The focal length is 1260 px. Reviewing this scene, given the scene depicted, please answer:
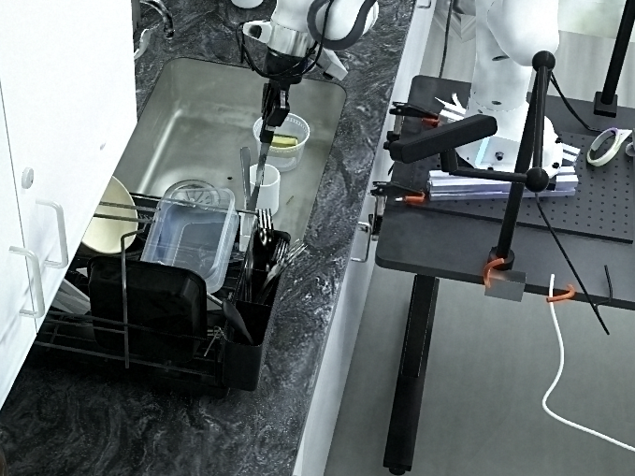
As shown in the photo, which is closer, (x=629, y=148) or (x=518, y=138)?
(x=518, y=138)

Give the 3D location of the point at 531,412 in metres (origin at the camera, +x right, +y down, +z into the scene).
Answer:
(0.530, 0.433, 3.127)

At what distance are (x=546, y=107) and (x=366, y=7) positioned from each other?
2.716 ft

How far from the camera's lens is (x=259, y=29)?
7.388ft

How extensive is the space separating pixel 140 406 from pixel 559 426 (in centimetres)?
141.7

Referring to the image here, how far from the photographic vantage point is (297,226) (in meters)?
2.514

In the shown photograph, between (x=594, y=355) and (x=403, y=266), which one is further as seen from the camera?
(x=594, y=355)

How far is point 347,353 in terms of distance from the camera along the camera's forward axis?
3005 mm

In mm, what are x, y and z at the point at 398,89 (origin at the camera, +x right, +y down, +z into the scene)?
(199, -364, 3088)

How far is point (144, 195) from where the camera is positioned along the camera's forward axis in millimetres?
2108

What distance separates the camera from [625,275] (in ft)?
8.017

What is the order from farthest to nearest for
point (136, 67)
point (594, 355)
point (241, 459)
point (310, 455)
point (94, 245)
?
1. point (594, 355)
2. point (136, 67)
3. point (310, 455)
4. point (94, 245)
5. point (241, 459)

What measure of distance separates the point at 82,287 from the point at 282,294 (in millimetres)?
343

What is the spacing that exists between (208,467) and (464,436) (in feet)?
4.118

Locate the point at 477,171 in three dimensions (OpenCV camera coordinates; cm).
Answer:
(24.1, -10.0, 190.4)

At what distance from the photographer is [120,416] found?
1.988 m

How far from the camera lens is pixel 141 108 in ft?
8.293

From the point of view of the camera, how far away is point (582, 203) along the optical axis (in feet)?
8.410

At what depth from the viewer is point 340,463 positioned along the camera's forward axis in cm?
298.7

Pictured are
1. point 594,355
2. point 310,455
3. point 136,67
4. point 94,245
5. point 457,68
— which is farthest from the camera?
point 457,68

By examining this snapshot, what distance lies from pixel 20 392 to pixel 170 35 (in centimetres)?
74.6

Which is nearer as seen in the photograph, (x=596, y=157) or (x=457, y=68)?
(x=596, y=157)

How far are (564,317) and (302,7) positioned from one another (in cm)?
148.3
